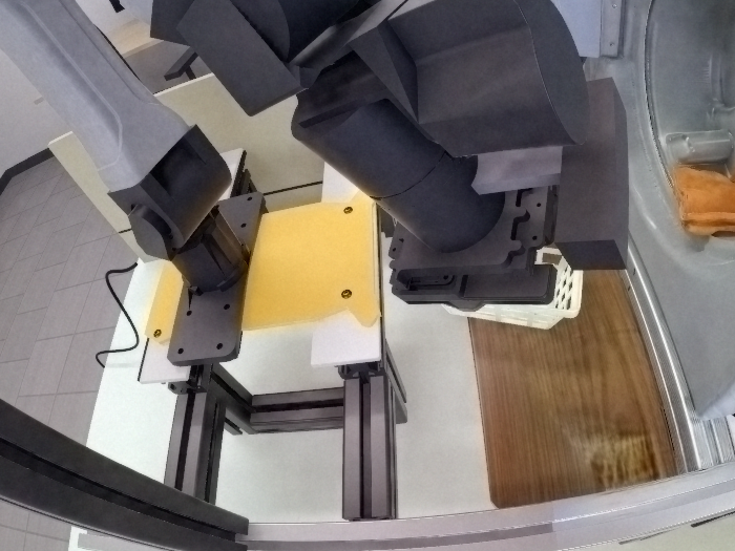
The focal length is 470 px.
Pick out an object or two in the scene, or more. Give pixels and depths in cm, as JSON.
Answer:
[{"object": "orange towel", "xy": [696, 191], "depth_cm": 33.7}]

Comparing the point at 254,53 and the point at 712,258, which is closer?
the point at 254,53

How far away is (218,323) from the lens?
0.389m

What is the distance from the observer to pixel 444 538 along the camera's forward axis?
0.310 metres

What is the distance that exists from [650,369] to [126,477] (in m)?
0.428

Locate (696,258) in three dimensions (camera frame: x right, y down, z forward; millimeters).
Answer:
(262, -20, 311)

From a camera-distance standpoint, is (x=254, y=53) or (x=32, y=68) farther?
(x=32, y=68)

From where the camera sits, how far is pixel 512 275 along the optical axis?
0.247 metres

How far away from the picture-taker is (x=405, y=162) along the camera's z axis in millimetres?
196

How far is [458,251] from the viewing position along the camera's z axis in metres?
0.248

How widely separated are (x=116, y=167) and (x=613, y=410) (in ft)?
1.449

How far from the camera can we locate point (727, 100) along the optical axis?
0.349m

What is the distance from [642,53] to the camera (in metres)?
0.363

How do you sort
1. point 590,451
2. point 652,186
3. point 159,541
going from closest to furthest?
point 159,541 < point 590,451 < point 652,186

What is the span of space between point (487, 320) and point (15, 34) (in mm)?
459

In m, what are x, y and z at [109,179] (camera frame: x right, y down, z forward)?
(-0.187, -0.074, 0.303)

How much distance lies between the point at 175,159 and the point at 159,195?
0.037 m

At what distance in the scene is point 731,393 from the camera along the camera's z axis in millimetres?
256
